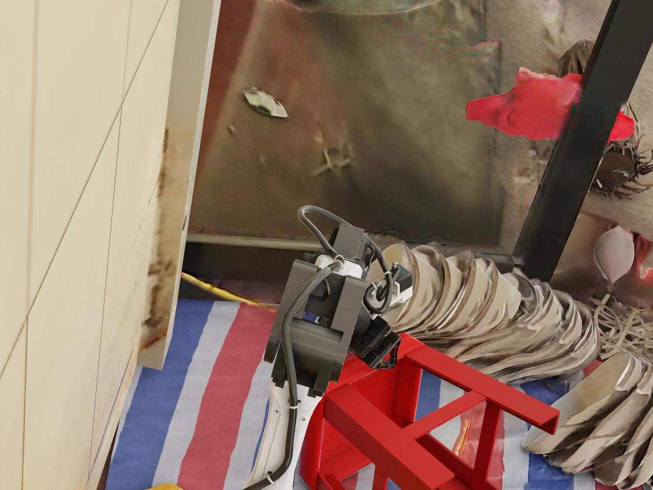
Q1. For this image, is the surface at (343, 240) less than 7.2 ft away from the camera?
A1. yes

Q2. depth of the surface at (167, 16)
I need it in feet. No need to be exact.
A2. Looking through the camera, the surface at (167, 16) is about 5 ft away.

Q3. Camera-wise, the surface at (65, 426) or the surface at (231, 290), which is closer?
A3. The nearer to the camera, of the surface at (65, 426) and the surface at (231, 290), is the surface at (65, 426).

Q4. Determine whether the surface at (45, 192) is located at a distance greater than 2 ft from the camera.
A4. yes

